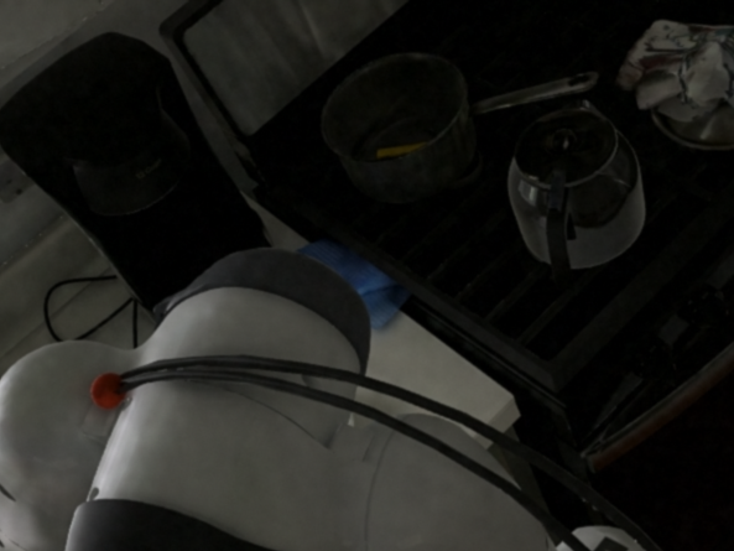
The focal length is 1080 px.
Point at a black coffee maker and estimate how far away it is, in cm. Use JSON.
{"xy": [99, 164], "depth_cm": 114.6}
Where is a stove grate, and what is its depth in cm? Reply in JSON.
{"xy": [628, 307], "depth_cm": 119.1}
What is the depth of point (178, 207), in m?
1.416
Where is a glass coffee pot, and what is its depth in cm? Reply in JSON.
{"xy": [569, 211], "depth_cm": 115.3}
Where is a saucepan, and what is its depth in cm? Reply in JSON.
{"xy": [370, 97], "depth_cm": 143.6}
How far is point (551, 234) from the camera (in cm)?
112.9
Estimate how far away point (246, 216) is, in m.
1.411
